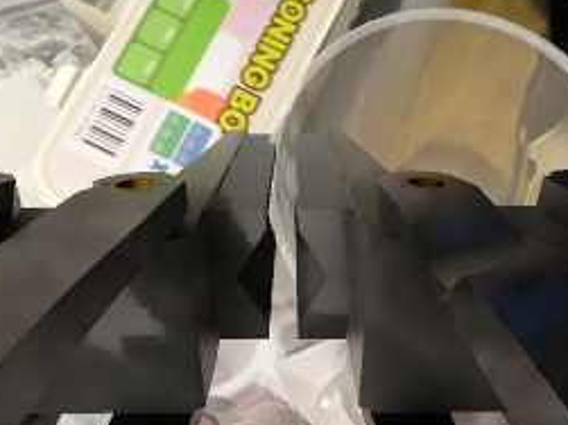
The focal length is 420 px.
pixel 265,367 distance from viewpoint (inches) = 9.8
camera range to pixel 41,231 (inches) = 1.4
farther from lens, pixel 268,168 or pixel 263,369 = pixel 263,369
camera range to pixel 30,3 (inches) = 10.9
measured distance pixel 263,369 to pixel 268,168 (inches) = 7.9
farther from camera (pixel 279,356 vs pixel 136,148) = pixel 279,356
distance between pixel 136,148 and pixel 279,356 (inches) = 5.8
